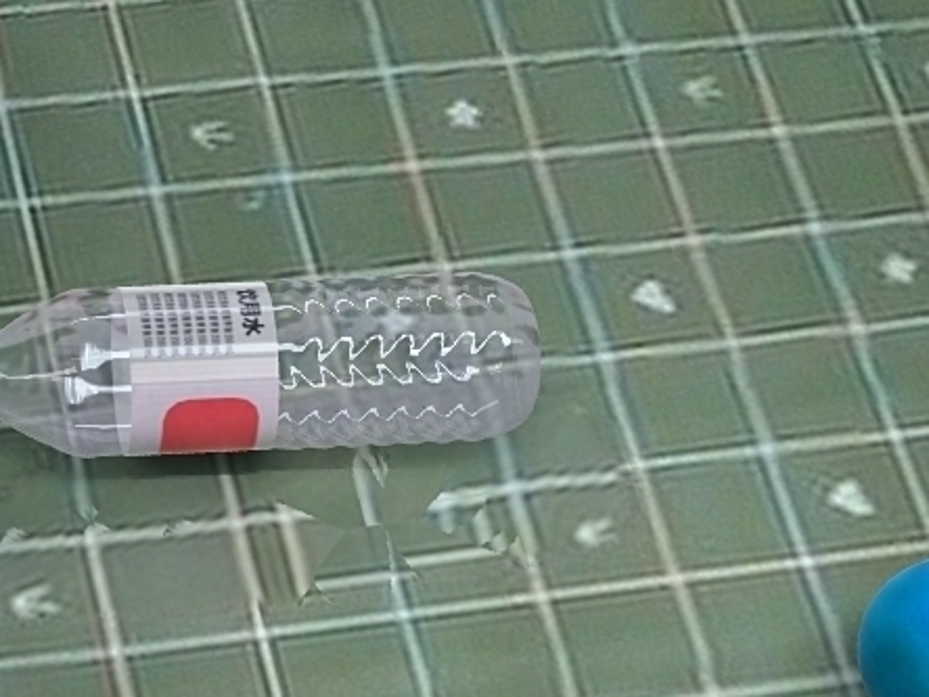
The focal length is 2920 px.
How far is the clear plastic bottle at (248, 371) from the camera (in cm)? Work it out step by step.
True span ≈ 5.7 cm
Edges: (245, 282), (251, 449)
Span in pixels = √((251 − 245)² + (449 − 282)²) = 167 px
Depth = focal length × true span / span in pixels = 2920 × 5.7 / 167 = 99.7 cm
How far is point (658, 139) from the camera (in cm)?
113.1
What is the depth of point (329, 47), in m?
1.134
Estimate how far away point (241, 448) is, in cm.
100.7
